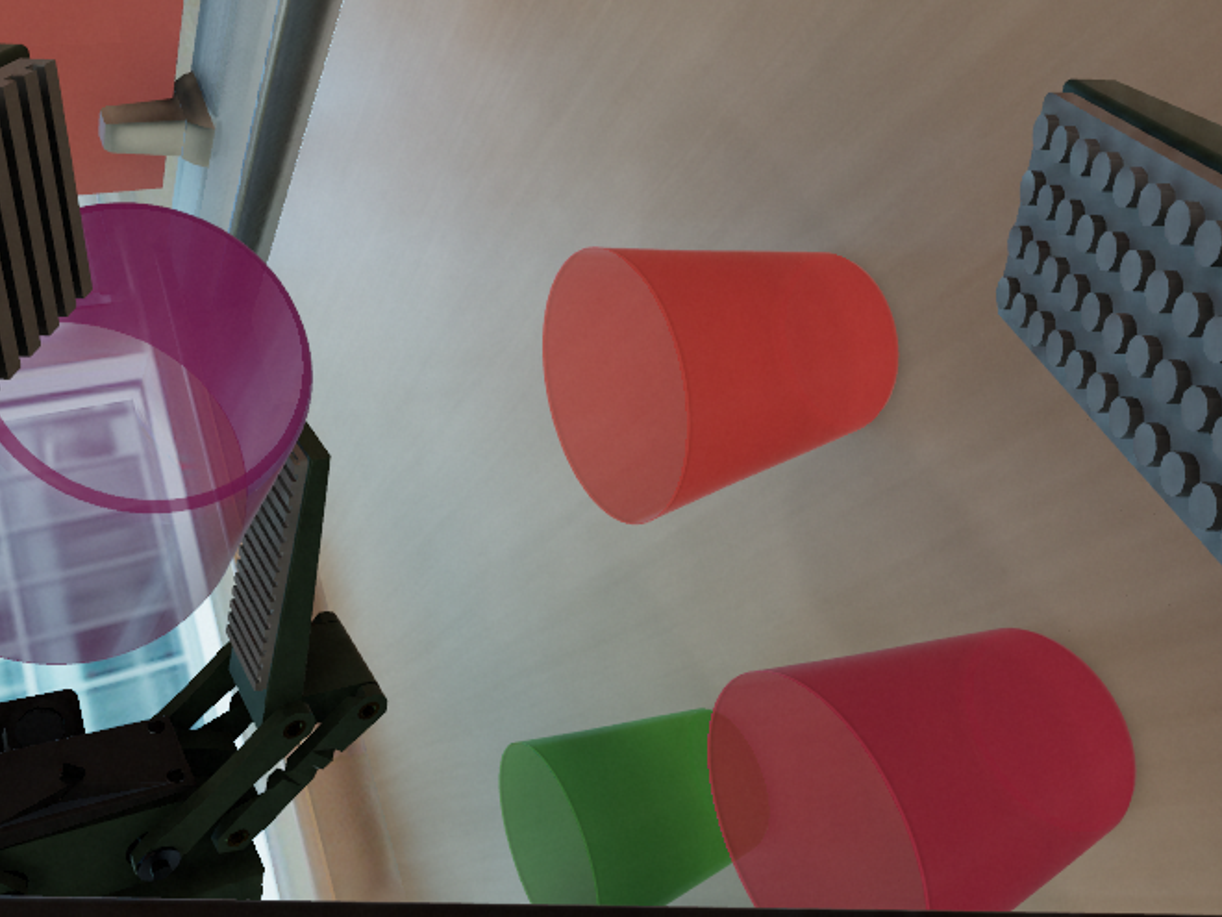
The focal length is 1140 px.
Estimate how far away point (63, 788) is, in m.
0.266
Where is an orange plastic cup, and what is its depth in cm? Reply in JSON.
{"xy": [748, 380], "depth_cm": 29.2}
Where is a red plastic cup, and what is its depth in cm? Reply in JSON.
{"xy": [984, 740], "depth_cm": 25.5}
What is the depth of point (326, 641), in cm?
30.1
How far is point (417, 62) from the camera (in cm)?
61.0
